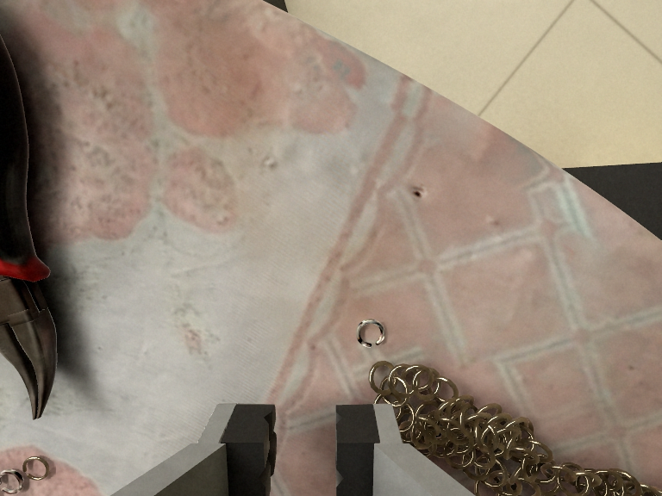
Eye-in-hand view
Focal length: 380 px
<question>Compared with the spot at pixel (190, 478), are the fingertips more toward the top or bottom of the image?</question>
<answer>Top.</answer>
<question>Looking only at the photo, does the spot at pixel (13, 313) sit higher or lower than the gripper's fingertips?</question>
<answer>Higher.</answer>
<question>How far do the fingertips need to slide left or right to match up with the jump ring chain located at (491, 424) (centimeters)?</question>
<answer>Right 5.5 cm.</answer>
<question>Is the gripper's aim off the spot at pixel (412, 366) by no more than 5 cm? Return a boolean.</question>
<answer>True</answer>
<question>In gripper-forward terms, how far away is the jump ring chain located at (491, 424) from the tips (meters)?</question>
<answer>0.011 m.</answer>
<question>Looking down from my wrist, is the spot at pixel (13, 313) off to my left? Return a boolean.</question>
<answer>True</answer>
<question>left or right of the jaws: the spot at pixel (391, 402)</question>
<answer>Right.</answer>
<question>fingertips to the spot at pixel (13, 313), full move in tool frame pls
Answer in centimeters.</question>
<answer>Left 8.3 cm, up 2.8 cm and forward 1.0 cm.</answer>
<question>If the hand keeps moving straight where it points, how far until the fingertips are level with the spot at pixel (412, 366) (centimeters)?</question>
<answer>1.3 cm.</answer>
